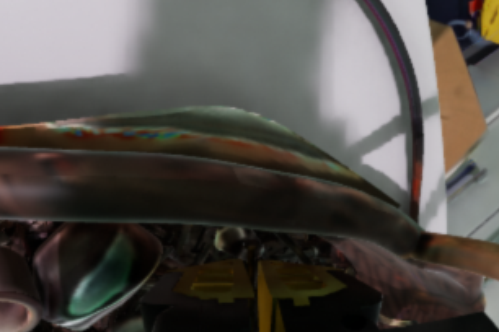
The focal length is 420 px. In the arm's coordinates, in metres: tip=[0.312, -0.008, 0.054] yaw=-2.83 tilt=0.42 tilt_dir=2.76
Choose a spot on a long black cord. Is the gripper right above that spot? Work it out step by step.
Long black cord: pixel (384, 15)
Going straight down, the gripper lands at: (236, 251)
Error right in the picture: about 0.055 m
Error up in the picture: about 0.094 m
Picture right, in the arm's axes = (cos(yaw), sin(yaw)) = (cos(-2.83), sin(-2.83)) = (-0.952, -0.307)
Picture up, in the arm's axes = (-sin(yaw), cos(yaw)) = (0.307, -0.952)
Move = error right * picture right + error up * picture up = 0.055 * (-0.952, -0.307) + 0.094 * (0.307, -0.952) = (-0.024, -0.106) m
New position = tip + move = (0.312, -0.008) + (-0.024, -0.106) = (0.288, -0.114) m
Length of the move = sqrt((-0.024)^2 + (-0.106)^2) = 0.109 m
Lined up (within 0.02 m)? 0.109 >= 0.02, so no
